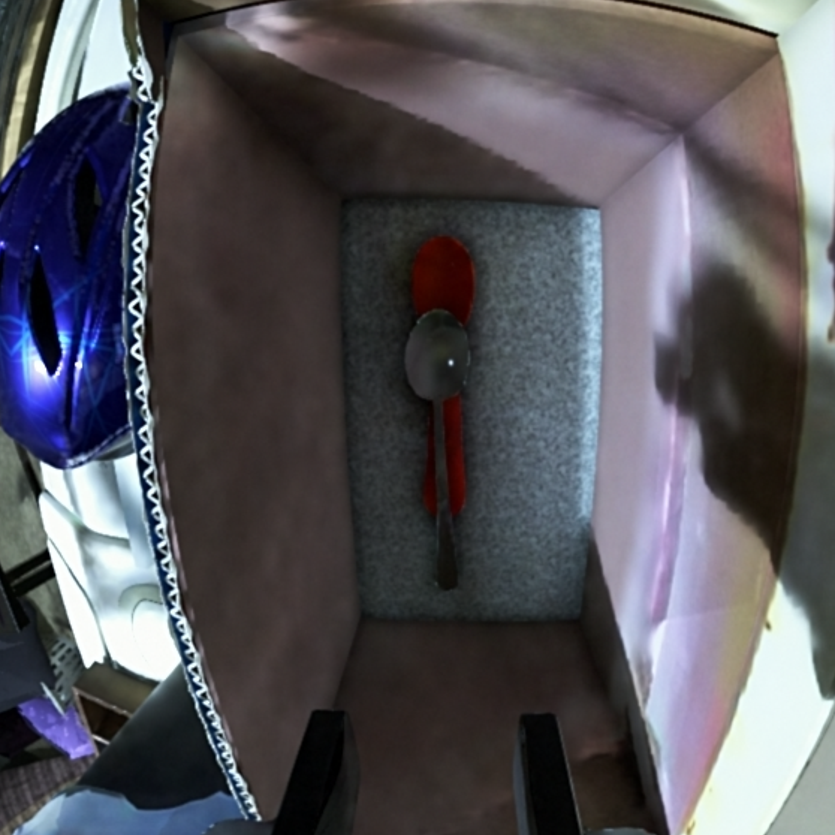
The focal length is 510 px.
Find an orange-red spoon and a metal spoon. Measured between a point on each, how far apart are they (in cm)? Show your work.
Orange-red spoon: pixel (439, 258), depth: about 27.5 cm
Metal spoon: pixel (439, 358), depth: about 27.7 cm
Difference across the image: about 5.6 cm
Depth difference = 27.7 - 27.5 = 0.2 cm
Total distance = sqrt(difference across the image^2 + depth difference^2) = sqrt(5.6^2 + 0.2^2) = 5.6 cm
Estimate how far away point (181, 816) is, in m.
0.149
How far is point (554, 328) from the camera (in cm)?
28.8
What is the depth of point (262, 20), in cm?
8.8
